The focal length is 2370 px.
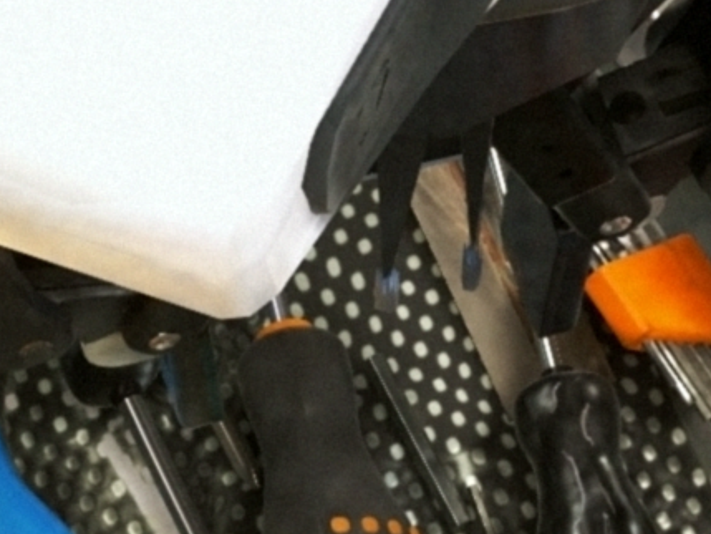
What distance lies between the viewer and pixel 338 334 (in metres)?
0.498

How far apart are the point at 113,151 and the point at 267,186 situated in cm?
1.2

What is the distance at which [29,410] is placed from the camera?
19.25 inches

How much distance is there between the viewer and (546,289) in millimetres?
379

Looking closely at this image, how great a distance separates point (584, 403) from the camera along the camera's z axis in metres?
0.465

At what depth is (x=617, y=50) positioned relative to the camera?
0.273 meters

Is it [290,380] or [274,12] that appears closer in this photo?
[274,12]

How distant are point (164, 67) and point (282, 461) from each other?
284 millimetres

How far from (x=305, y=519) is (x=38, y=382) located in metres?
0.075

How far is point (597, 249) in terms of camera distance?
1.569 ft

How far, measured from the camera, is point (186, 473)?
0.483 meters

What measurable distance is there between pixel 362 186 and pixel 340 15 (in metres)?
0.333

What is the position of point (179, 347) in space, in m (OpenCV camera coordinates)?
(-0.026, 0.012, 0.357)

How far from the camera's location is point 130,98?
182mm

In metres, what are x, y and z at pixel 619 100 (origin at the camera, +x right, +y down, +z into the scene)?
(0.040, -0.025, 0.356)
